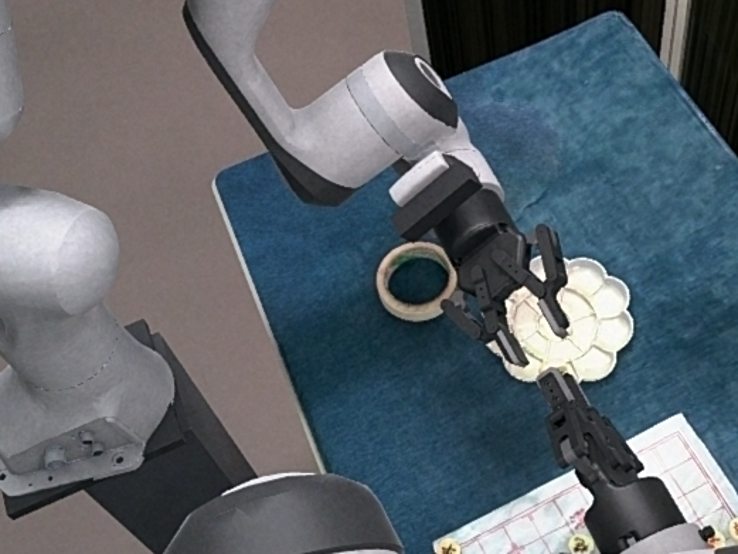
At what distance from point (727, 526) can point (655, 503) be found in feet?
0.829

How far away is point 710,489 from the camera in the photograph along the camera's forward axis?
3.480 ft

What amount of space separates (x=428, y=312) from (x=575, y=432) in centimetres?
37.7

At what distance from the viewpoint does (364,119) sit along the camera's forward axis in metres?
0.995

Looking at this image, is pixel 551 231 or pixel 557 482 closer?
pixel 551 231

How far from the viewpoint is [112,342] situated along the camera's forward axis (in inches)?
42.68

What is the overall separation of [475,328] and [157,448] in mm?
403

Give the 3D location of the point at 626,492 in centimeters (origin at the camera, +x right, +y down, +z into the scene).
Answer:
(20.8, 17.3, 83.9)

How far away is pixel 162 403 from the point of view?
3.901 ft

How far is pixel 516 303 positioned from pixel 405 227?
0.262 m

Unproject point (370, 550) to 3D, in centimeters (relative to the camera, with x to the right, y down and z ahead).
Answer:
(0.1, 11.1, 42.8)

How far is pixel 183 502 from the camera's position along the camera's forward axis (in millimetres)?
1332

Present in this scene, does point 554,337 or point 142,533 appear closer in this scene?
point 554,337

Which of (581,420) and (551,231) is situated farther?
(551,231)

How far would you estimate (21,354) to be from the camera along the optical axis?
1.005m

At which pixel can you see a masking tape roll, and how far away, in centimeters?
[439,257], 124.1 centimeters

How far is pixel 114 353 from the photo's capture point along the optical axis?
3.577 feet

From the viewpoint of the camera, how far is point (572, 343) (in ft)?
3.836
